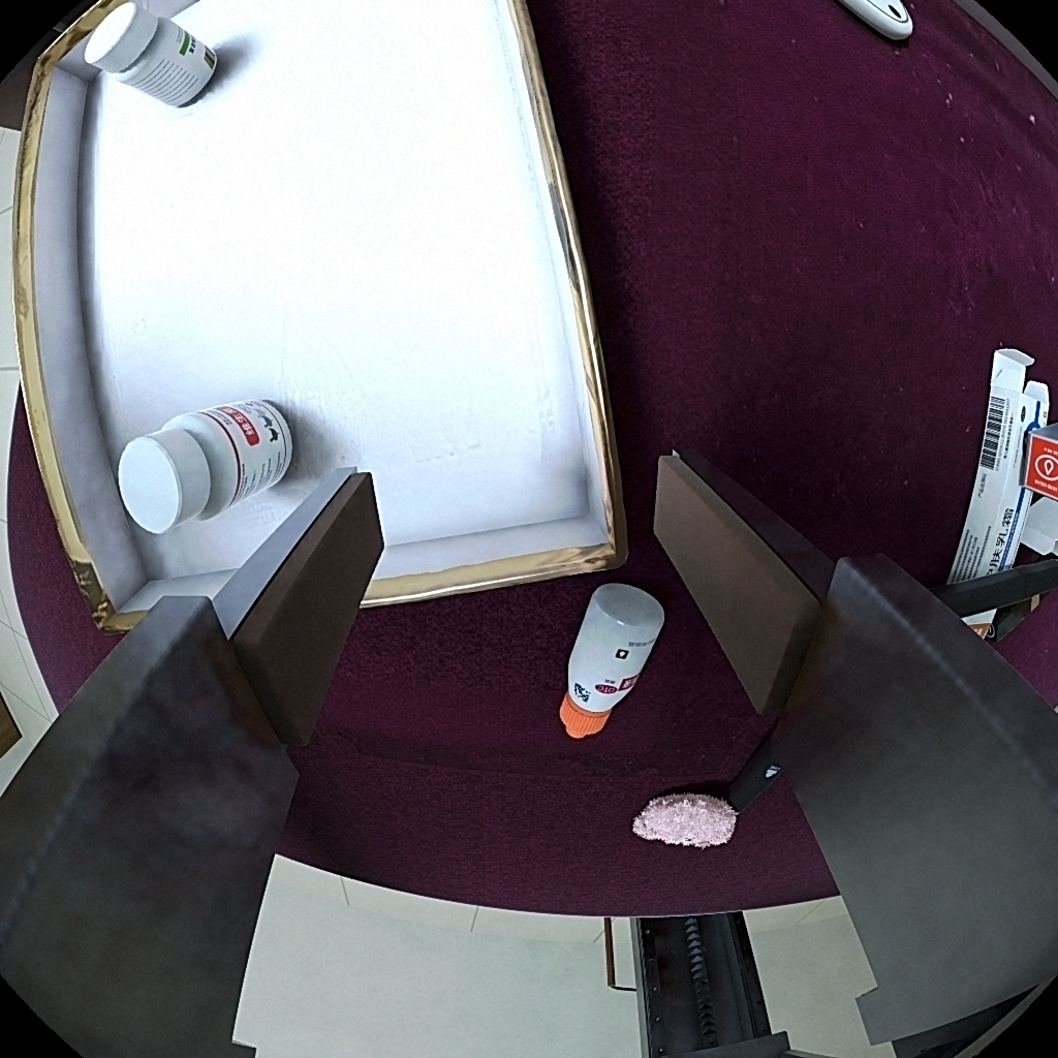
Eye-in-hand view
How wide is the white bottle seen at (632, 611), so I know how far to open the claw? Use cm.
I'd estimate 2.7 cm.
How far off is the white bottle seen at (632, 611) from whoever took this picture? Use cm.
I'd estimate 16.1 cm.
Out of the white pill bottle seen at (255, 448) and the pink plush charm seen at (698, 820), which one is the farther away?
The pink plush charm is farther.
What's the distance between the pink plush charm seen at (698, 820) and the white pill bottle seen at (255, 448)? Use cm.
It's about 25.8 cm.
